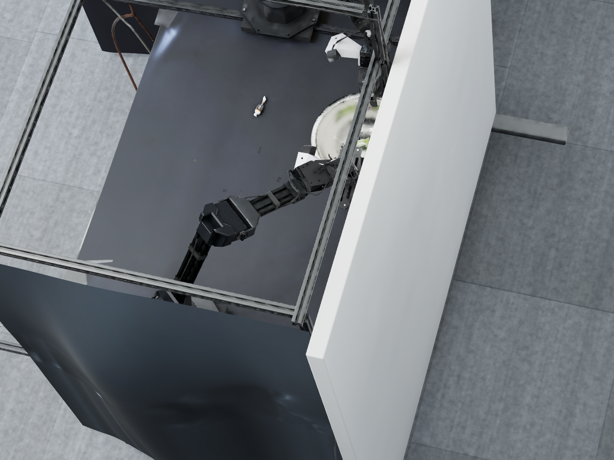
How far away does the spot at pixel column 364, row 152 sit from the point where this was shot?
4.19 meters

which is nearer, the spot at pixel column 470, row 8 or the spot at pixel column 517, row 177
The spot at pixel column 470, row 8

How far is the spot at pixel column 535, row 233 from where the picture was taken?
4.85 meters

